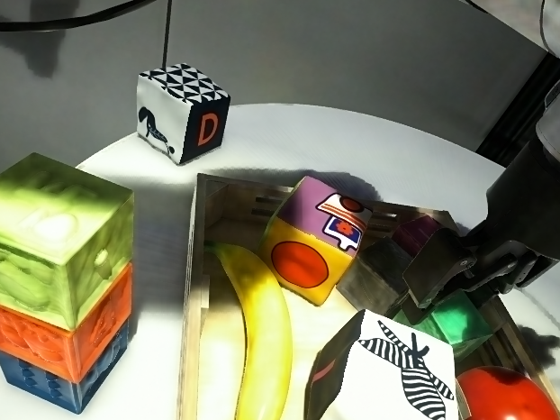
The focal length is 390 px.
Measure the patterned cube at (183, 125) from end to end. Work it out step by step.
True size: about 12.7 cm
Endpoints: (183, 63), (183, 162)
Apparent size = 162 - 63 = 99 px
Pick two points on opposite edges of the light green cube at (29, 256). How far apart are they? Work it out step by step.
True size: about 7.4 cm
Endpoints: (10, 308), (65, 164)
Apparent size = sqrt((65 - 10)^2 + (308 - 164)^2) = 154 px
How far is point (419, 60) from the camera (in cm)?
102.7
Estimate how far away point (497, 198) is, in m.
0.270
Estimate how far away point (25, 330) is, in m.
0.203
